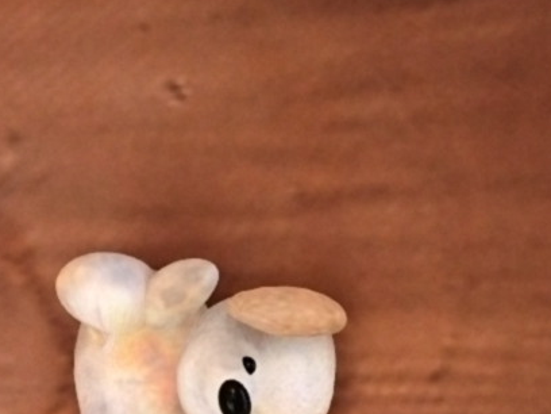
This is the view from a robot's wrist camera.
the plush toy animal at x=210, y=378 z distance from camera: 8 in.
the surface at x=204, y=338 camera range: 8 in.
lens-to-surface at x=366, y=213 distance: 9 in.
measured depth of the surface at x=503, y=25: 9 in.
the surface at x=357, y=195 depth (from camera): 9 in.
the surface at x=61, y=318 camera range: 9 in.
